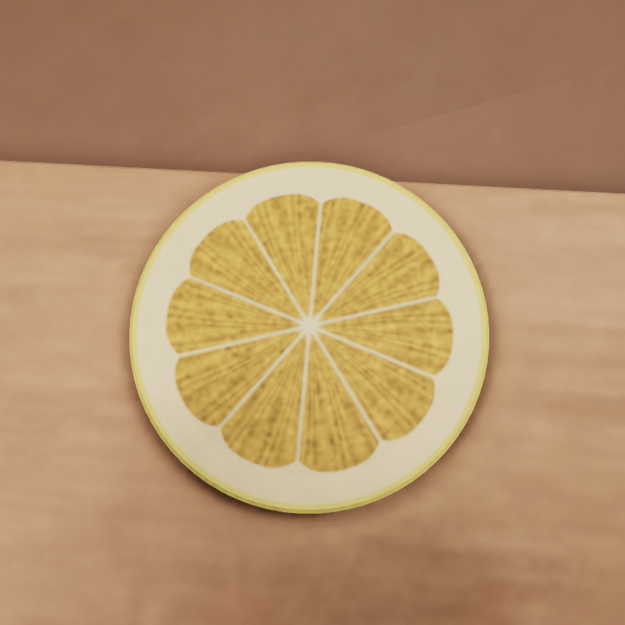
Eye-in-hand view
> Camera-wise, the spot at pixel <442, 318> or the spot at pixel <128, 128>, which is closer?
The spot at pixel <442, 318>.
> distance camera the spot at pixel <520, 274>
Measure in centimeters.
12.0 cm.
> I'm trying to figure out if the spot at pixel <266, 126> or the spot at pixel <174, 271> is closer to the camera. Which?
The spot at pixel <174, 271>.
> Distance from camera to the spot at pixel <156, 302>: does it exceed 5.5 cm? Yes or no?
Yes.
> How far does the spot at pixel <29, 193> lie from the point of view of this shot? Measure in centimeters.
12.4 cm.
